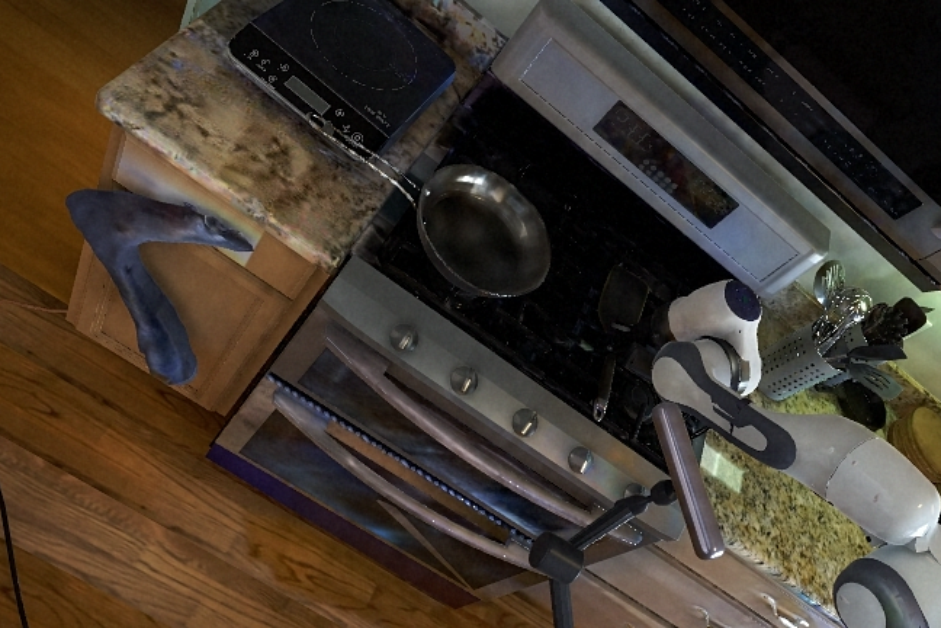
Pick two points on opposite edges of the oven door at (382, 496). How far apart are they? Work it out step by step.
Real size ≈ 75.4 cm
Edges: (241, 405), (525, 588)
Size in the image = √((525 − 241)² + (588 − 405)²) = 338 px
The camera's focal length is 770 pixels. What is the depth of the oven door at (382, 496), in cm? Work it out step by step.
Distance = focal length × real size ÷ size in the image = 770 × 75.4 ÷ 338 = 171.8 cm
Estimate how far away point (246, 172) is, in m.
1.211
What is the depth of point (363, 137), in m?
1.311
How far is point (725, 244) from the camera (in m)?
1.592
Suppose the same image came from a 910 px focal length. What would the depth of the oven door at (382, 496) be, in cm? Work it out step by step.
Distance = focal length × real size ÷ size in the image = 910 × 75.4 ÷ 338 = 203.0 cm
